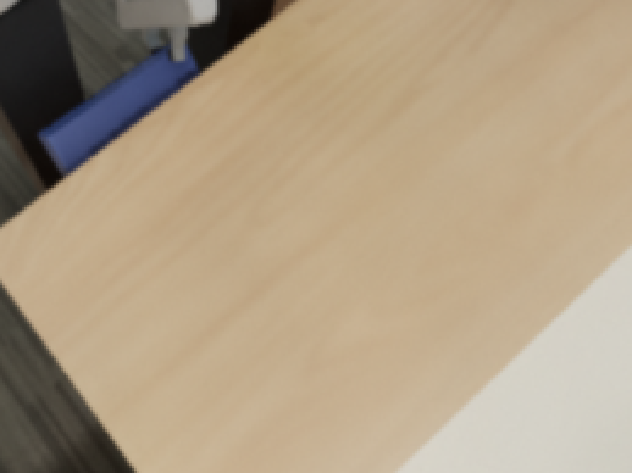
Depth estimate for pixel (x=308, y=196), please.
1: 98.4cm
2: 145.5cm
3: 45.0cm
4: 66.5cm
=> 4
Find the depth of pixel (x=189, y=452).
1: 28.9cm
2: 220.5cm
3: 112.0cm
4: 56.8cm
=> 4
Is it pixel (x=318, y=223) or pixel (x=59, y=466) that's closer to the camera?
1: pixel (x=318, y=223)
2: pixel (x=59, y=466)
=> 1
